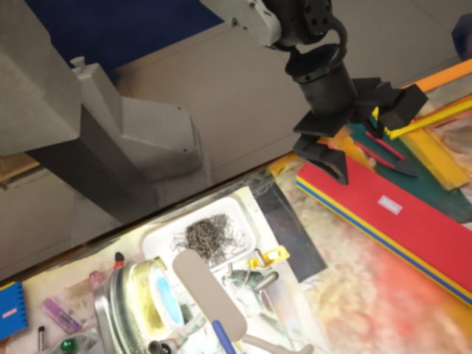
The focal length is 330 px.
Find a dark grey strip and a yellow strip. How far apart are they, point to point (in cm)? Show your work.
Dark grey strip: at (294, 240), depth ≈ 53.0 cm
Yellow strip: at (439, 168), depth ≈ 54.3 cm
Gap in the image plane ≈ 27.0 cm
Depth gap = 54.3 - 53.0 = 1.3 cm
Straight-line distance = √(gap in the image plane² + depth gap²) = √(27.0² + 1.3²) = 27.0 cm
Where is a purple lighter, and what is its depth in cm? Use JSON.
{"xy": [69, 326], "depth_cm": 50.7}
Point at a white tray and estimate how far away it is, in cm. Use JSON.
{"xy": [161, 241], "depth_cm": 55.7}
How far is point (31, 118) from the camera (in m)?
0.58
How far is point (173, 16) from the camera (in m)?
1.75
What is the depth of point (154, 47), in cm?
184.9
